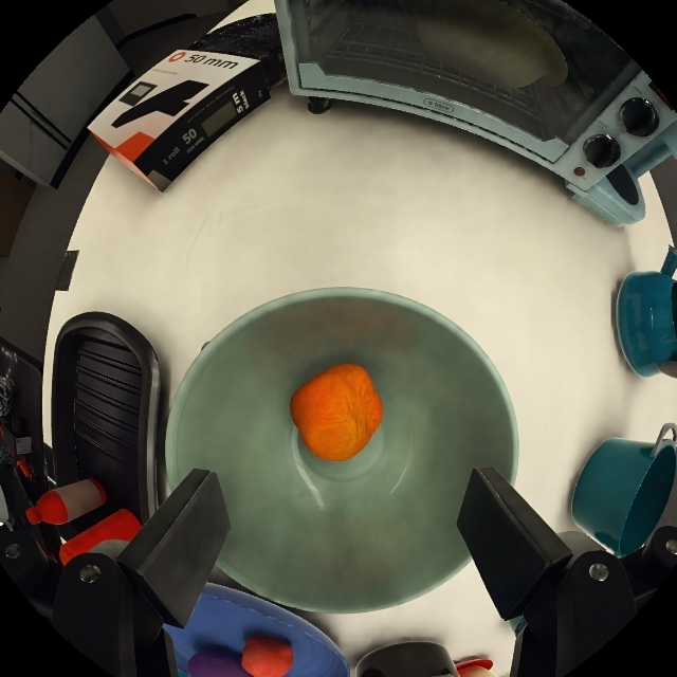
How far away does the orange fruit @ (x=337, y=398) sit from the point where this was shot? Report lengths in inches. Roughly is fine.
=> 5
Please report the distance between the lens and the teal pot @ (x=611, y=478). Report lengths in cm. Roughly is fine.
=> 14
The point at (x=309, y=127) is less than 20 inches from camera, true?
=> Yes
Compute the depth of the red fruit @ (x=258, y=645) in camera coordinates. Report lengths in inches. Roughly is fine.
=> 6
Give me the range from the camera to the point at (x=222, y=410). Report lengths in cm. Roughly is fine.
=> 14
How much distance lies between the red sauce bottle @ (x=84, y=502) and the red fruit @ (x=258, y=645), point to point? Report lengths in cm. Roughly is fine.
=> 21
